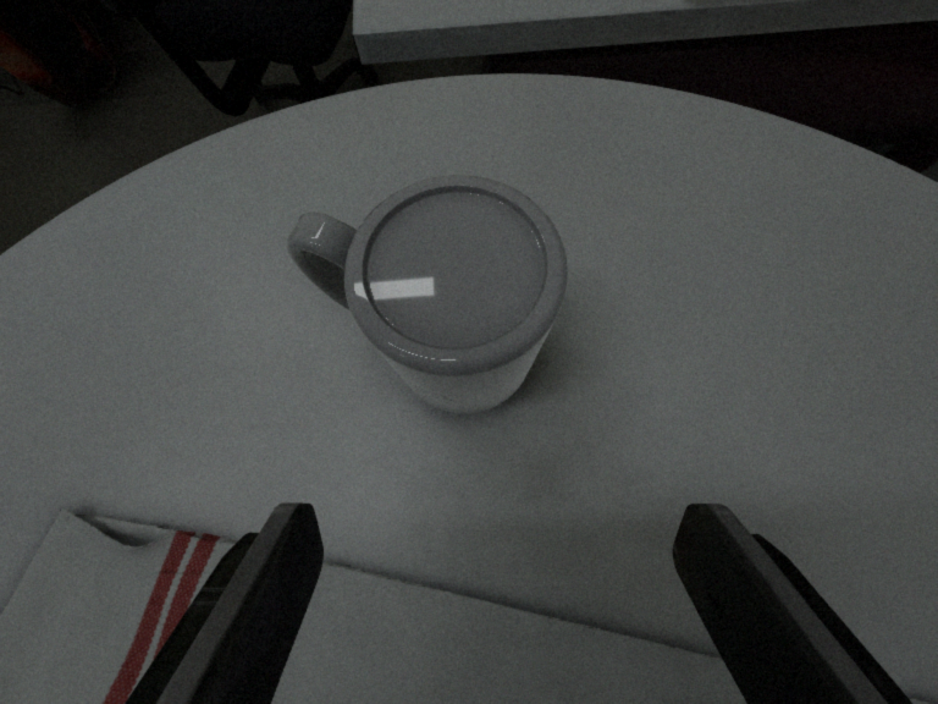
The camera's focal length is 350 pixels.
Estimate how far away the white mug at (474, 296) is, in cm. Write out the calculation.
Physical size ≈ 8.3 cm
Endpoints: (384, 200), (534, 360)
Size in pixels = sqrt((534 - 384)^2 + (360 - 200)^2) = 219 px
Depth = focal length * physical size / size in pixels = 350 * 8.3 / 219 = 13.3 cm
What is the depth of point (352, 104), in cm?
28.3
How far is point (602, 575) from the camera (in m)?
0.18
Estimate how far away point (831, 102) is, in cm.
40.6
